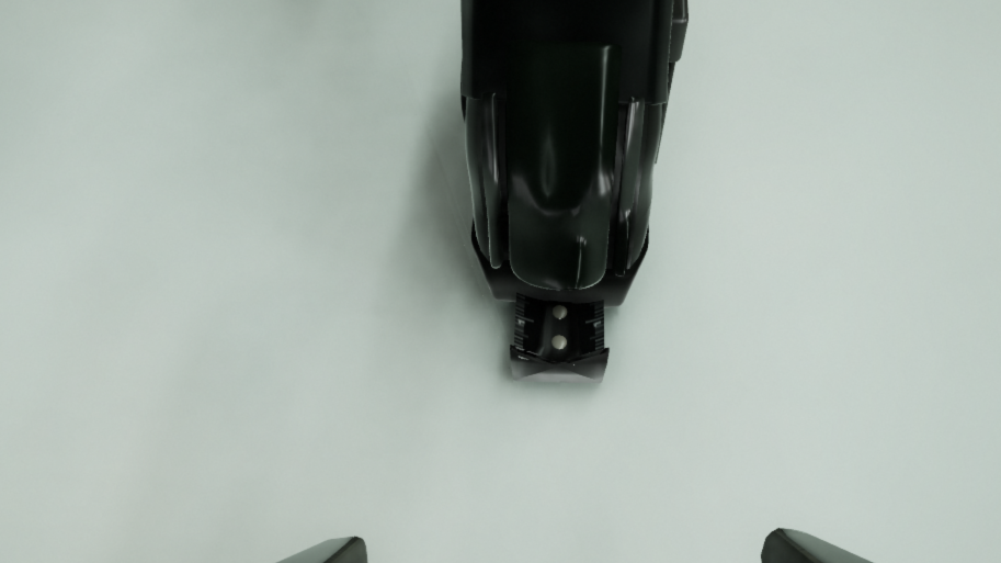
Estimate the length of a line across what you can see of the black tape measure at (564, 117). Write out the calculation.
True size ≈ 4.2 cm
Endpoints: (462, 117), (665, 117)
Size in pixels = 665 - 462 = 203 px
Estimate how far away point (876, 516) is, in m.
0.173
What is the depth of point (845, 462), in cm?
17.9
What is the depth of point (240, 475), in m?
0.179
